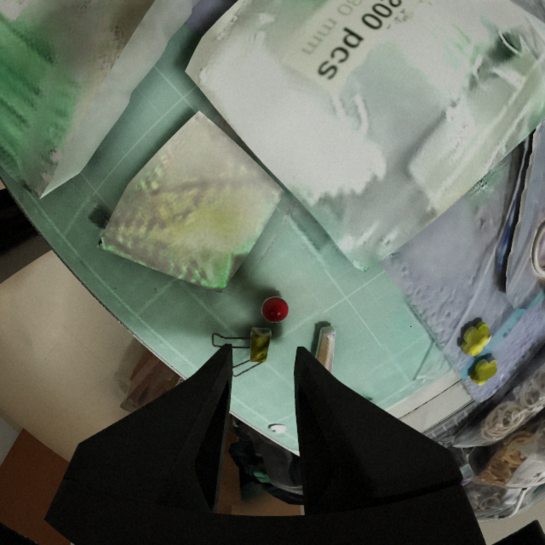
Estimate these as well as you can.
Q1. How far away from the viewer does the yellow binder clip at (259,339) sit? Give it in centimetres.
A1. The camera is 12 centimetres from the yellow binder clip at (259,339).

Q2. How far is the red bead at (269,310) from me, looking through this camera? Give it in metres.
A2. It's about 0.11 metres away.

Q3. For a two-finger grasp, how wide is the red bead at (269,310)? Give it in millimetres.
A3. Somewhere near 10 millimetres.

